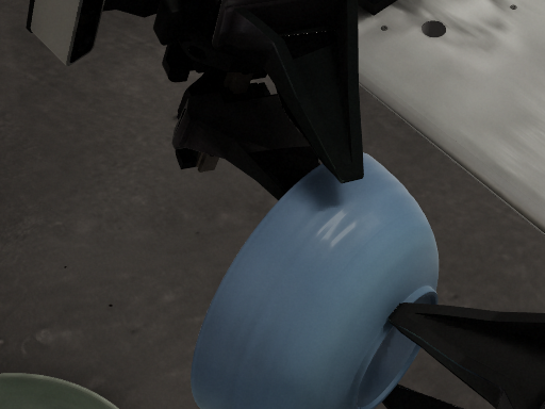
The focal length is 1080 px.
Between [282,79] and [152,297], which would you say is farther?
[152,297]

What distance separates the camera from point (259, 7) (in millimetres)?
420

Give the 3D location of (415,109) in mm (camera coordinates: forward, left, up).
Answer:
(783, -104, 69)

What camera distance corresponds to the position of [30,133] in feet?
2.54

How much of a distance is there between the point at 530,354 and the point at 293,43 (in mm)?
154

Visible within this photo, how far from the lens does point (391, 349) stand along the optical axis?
0.45 metres

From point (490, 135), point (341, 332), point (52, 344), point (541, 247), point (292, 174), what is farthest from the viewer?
point (490, 135)

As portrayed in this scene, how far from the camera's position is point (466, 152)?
2.483 ft

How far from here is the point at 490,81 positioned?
79.9 cm

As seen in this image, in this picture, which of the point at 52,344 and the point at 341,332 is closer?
the point at 341,332

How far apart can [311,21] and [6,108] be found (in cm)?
40.6

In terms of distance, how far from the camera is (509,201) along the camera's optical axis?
0.73 meters

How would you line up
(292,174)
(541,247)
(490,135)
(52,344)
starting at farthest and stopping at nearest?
(490,135) > (541,247) > (52,344) > (292,174)

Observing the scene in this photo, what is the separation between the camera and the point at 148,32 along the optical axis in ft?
2.76

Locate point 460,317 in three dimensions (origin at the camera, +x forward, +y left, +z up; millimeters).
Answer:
(419, -73, -44)

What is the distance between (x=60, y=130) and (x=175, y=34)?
0.34m

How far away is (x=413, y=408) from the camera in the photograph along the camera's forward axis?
0.48m

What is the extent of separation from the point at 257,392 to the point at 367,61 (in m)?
0.43

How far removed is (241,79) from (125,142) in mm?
306

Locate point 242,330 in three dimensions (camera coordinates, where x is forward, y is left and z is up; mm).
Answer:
(418, 12, -49)

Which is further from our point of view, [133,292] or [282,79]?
[133,292]

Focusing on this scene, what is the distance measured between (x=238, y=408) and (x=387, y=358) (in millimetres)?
66

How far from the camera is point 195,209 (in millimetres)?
729
